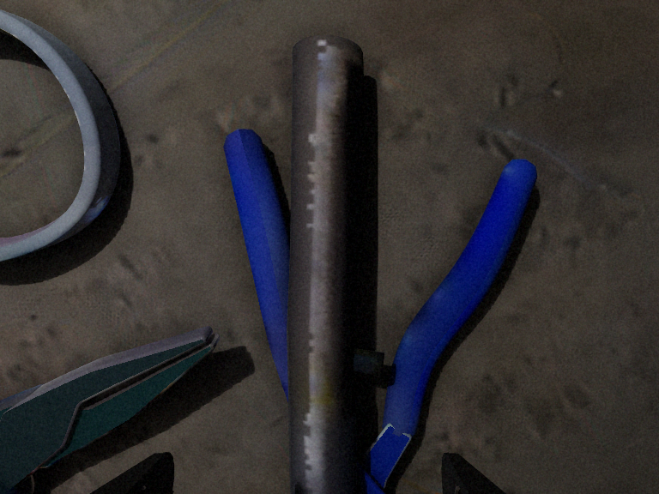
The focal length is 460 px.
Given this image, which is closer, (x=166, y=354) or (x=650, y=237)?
(x=166, y=354)

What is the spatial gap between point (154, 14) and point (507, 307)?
129 mm

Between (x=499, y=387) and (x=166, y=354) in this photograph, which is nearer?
(x=166, y=354)

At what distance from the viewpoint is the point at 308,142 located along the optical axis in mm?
110

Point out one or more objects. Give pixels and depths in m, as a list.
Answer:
- green handled needle nose pliers (89, 402): 0.118 m
- long grey rod (319, 445): 0.110 m
- blue handled pliers (512, 196): 0.119 m

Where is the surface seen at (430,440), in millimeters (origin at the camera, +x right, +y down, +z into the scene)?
(31, 60, 141)

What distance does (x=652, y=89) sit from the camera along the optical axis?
13.4 cm

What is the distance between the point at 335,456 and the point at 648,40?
0.147 meters

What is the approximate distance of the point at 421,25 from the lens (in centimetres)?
12.7

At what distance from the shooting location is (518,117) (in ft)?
0.433

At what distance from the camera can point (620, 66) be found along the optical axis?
5.22 inches

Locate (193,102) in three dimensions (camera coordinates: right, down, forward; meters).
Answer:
(-0.037, -0.039, 0.125)

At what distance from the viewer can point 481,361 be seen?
13.9 cm

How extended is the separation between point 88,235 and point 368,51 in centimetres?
9.2

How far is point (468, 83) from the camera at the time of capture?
5.11 inches

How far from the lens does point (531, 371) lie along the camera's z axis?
141 millimetres

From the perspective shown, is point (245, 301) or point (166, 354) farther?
point (245, 301)

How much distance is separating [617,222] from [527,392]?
0.059m
